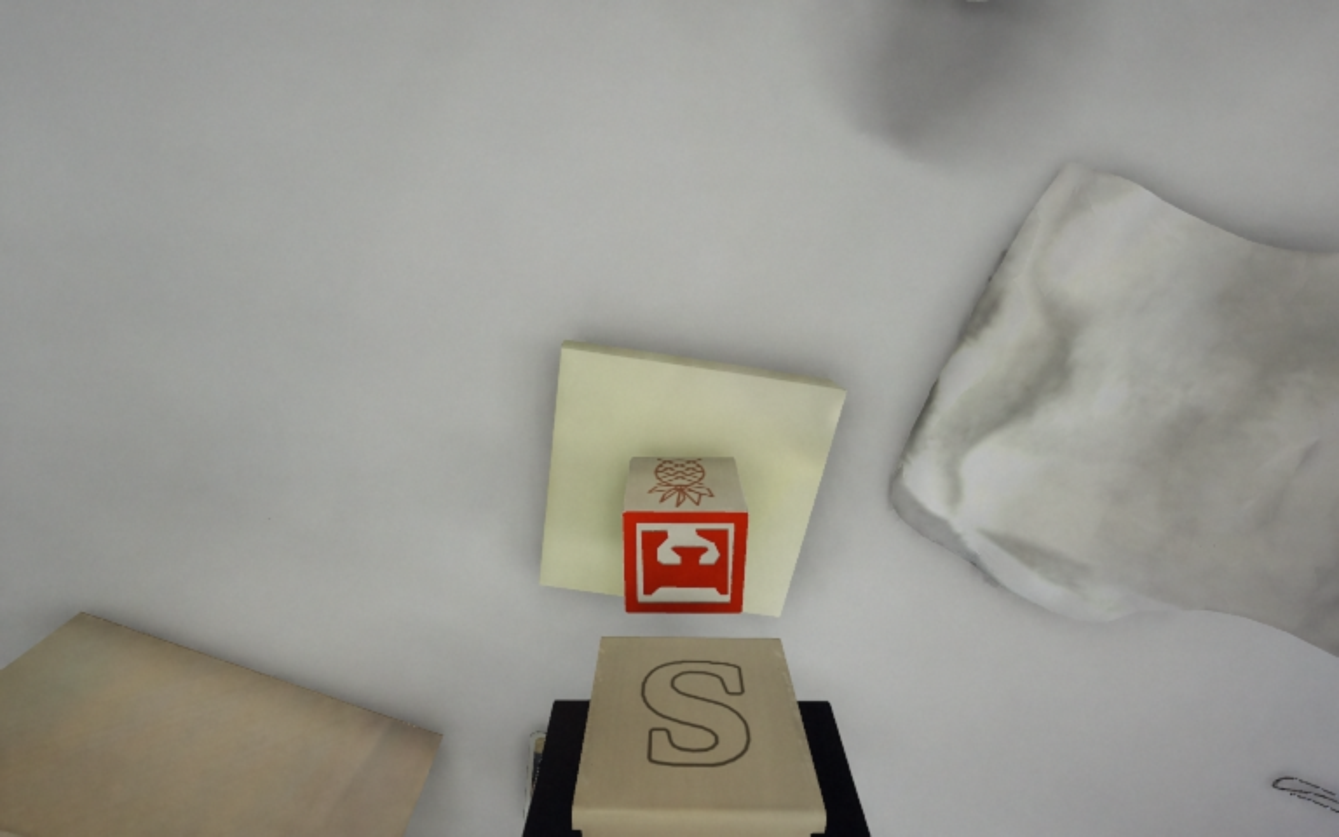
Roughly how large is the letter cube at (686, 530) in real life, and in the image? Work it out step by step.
Physical size ≈ 4.1 cm
Edges: (686, 456), (686, 613)
Apparent size = 613 − 456 = 157 px
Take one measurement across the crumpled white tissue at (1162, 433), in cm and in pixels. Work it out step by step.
Physical size ≈ 11.4 cm
Edges: (1096, 622), (1232, 233)
Apparent size = √((1232 − 1096)² + (622 − 233)²) = 412 px
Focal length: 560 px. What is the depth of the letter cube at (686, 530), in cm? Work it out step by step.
Depth = focal length × physical size ÷ apparent size = 560 × 4.1 ÷ 157 = 14.6 cm
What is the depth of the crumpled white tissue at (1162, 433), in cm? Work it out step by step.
Depth = focal length × physical size ÷ apparent size = 560 × 11.4 ÷ 412 = 15.5 cm
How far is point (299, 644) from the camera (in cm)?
20.0
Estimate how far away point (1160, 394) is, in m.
0.151
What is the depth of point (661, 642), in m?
0.092
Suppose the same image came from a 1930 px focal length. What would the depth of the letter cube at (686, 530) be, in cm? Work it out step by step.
Depth = focal length × physical size ÷ apparent size = 1930 × 4.1 ÷ 157 = 50.4 cm
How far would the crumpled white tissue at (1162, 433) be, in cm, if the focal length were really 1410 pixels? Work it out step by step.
Depth = focal length × physical size ÷ apparent size = 1410 × 11.4 ÷ 412 = 39.0 cm
